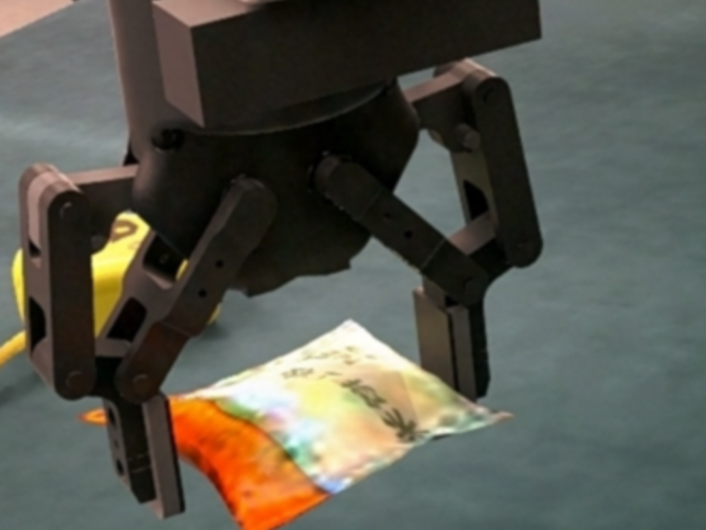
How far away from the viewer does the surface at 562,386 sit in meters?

0.904 m.

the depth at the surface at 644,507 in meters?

0.821 m.

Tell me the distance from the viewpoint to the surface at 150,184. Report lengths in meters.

0.667 m.

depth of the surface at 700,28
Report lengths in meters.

1.220 m.

